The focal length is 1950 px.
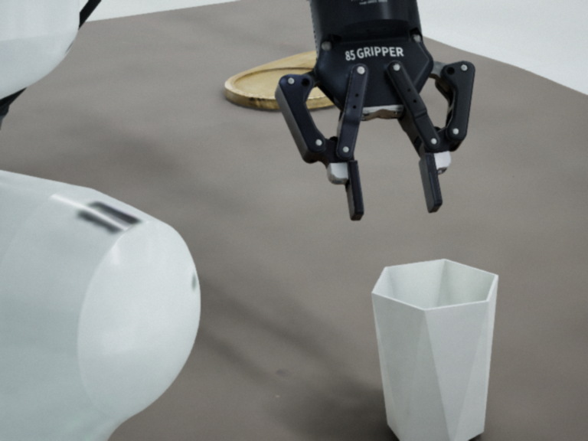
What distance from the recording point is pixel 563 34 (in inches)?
89.42

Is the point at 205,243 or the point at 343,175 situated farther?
the point at 205,243

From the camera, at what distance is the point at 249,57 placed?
217.5 cm

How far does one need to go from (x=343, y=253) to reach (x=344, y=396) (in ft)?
0.903

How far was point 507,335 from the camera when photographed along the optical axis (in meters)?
1.448

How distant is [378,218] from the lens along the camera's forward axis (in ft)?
5.541

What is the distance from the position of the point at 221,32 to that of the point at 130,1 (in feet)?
0.688

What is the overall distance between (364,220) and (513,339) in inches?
10.97

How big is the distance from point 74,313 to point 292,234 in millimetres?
798

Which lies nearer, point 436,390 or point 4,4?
point 4,4

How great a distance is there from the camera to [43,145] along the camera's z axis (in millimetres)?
1869

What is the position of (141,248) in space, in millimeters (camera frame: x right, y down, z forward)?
(-69, 13, 881)

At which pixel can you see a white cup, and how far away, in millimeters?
[442,390], 1249 millimeters

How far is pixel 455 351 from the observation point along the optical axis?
1.241 metres

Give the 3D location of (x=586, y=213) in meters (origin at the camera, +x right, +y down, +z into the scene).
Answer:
(0.254, -0.006, 1.694)

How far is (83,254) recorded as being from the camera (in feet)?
2.858

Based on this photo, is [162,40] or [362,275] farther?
[162,40]

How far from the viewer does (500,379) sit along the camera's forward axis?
54.20 inches
